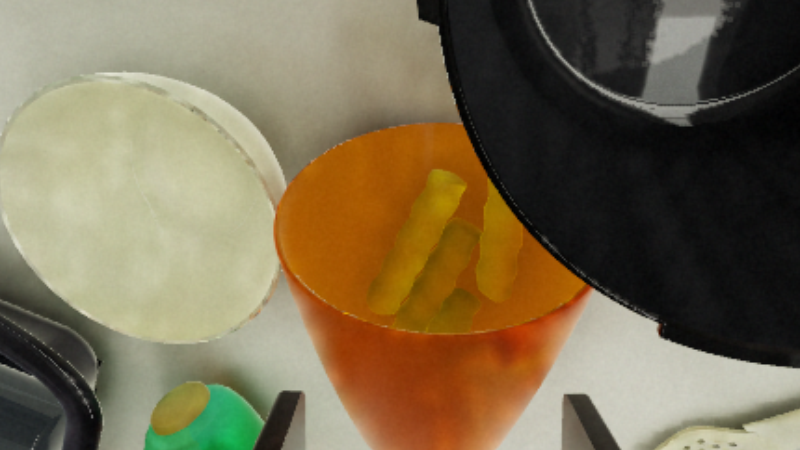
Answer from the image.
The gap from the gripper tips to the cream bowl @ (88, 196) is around 13 centimetres.
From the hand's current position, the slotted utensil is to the right.
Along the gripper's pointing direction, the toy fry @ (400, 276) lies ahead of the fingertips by 1 centimetre.
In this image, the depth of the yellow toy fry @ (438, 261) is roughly 17 centimetres.
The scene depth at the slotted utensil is 19 centimetres.
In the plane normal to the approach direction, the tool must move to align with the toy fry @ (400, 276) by 1 centimetre left and 4 centimetres up.
